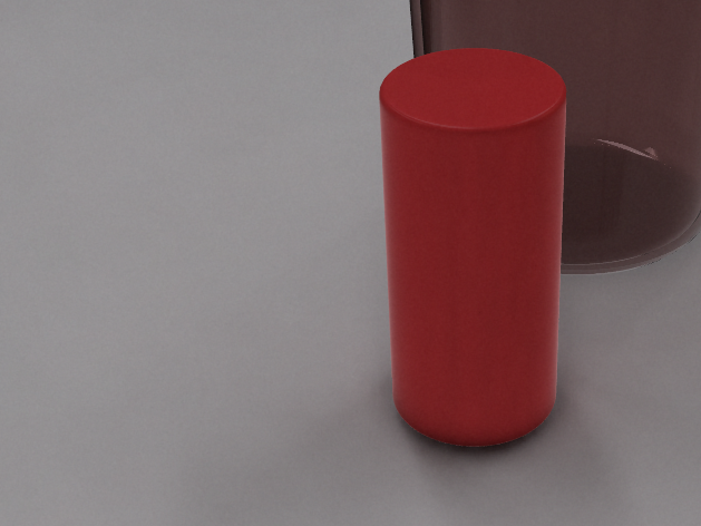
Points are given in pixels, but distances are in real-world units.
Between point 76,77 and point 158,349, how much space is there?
121 mm

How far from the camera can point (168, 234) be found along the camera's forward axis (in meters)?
0.277

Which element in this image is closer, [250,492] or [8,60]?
[250,492]

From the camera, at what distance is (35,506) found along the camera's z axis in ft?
0.696

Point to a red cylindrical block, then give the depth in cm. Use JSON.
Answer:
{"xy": [470, 262], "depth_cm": 19.6}

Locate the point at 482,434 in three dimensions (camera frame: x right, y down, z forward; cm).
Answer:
(2.1, 2.8, 21.5)

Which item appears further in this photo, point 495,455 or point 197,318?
point 197,318

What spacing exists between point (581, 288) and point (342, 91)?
10.0 cm

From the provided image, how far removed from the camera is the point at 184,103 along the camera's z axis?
327 millimetres

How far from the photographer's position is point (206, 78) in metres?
0.338

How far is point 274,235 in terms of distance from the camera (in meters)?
0.275

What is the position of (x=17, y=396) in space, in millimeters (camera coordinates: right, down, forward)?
(-58, 23, 236)

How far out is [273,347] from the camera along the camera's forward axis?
0.798 feet

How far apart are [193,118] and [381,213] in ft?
0.211

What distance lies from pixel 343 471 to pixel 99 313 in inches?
2.60

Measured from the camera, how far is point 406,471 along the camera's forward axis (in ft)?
0.700

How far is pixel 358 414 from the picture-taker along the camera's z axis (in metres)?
0.226

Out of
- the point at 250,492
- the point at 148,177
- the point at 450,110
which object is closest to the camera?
the point at 450,110
